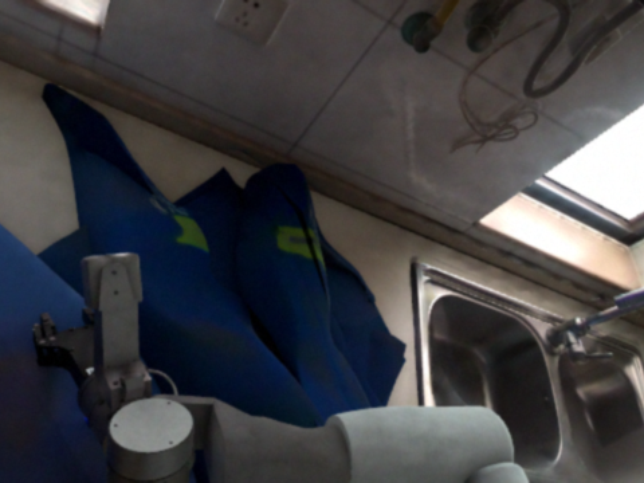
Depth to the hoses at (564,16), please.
68.8 centimeters
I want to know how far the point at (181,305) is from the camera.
72.9 centimeters
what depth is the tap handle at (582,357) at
117.5 centimeters
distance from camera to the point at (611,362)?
133.2 centimeters
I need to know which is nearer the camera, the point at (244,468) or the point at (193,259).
the point at (244,468)
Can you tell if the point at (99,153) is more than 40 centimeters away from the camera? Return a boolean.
true
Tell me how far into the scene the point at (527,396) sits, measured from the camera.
121.9 centimeters
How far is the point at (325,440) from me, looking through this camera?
47.5 centimeters
